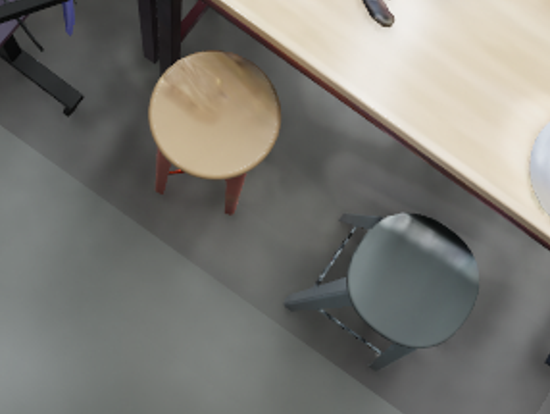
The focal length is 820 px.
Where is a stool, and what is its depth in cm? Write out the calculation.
Position in the image: (225, 120)
Opposite edges: (148, 108), (272, 146)
Size in the image = sqrt((272 - 148)^2 + (146 - 108)^2) = 130 px
True size: about 33.0 cm
Distance = focal length * true size / size in the image = 820 * 33.0 / 130 = 208.2 cm
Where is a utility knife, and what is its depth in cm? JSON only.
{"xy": [375, 6], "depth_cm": 181.2}
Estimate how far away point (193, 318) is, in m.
2.64
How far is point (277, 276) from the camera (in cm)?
269.5
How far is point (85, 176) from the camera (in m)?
2.71
